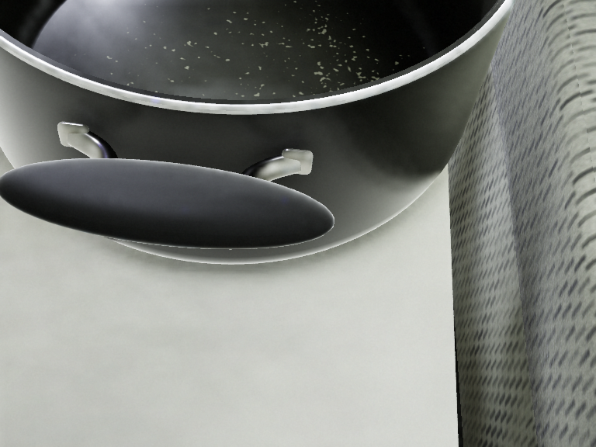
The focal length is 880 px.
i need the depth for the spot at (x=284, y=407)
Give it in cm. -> 32
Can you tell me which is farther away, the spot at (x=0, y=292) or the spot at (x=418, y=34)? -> spot at (x=418, y=34)
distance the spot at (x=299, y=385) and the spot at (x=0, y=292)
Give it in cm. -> 12
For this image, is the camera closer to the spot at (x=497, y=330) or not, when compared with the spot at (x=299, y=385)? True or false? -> false
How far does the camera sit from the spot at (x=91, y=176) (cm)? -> 25
